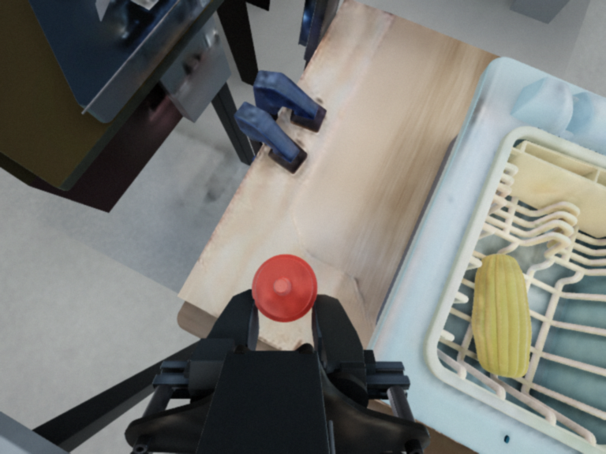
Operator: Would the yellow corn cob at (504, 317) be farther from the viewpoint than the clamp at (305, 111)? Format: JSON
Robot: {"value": false}
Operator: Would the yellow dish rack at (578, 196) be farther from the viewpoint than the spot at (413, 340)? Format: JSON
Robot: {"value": true}
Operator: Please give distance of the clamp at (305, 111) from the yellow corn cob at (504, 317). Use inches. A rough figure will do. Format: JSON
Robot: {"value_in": 9}
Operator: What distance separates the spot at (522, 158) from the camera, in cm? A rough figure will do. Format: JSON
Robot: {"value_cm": 20}
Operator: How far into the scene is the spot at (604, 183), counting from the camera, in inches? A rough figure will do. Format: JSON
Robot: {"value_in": 8}
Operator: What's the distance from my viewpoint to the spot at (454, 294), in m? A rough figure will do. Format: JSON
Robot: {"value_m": 0.18}
